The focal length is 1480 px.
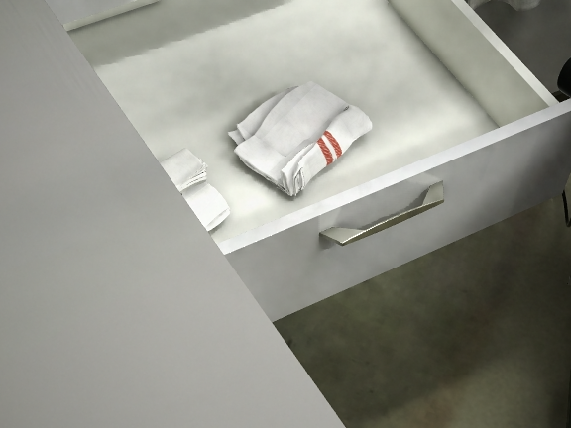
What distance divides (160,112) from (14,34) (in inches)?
19.01

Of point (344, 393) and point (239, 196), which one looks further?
point (344, 393)

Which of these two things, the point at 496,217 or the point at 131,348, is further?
the point at 496,217

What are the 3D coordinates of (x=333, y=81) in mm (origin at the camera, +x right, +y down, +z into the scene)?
(67, -185, 2068)

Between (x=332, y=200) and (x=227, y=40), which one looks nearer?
(x=332, y=200)

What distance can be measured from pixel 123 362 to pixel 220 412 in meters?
0.098

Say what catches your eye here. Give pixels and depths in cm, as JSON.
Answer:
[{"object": "red striped white towel", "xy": [325, 129], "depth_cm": 196.3}]

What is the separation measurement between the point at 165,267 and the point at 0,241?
0.504ft

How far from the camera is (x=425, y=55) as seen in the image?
6.959ft

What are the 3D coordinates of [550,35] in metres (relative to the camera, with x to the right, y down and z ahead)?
(0.461, -0.311, 2.569)

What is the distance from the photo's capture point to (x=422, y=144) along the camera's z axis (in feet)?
6.600

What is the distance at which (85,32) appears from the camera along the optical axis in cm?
207.7

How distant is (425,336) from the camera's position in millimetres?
2482

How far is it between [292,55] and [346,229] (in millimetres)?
415

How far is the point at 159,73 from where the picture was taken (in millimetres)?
2041

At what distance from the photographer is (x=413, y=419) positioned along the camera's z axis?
237.6 cm

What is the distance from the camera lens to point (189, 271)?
136.0 cm

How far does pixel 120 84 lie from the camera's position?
202.0 centimetres
